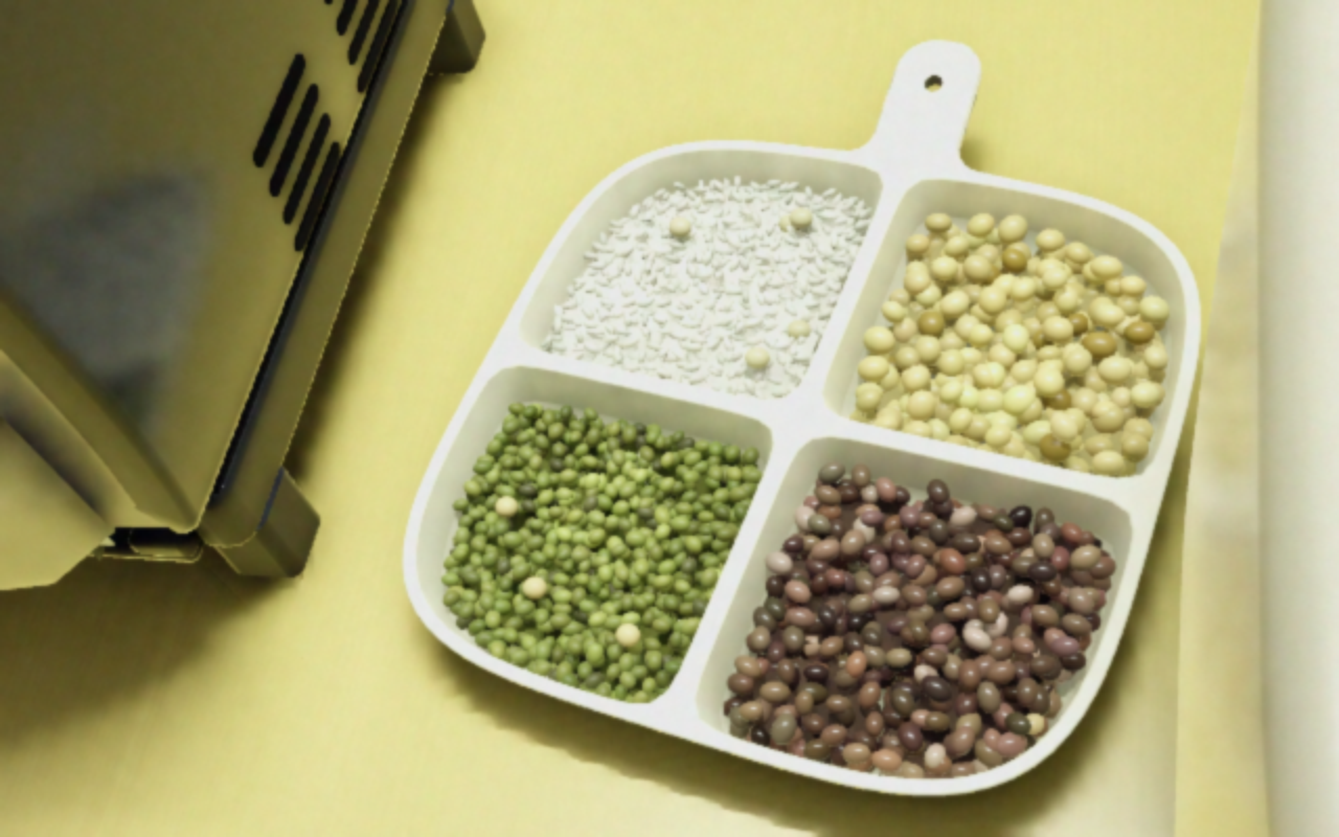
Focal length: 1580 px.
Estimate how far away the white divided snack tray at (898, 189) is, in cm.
38.9
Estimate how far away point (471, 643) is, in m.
0.356
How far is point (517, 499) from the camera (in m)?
0.382
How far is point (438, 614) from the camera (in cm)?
35.6
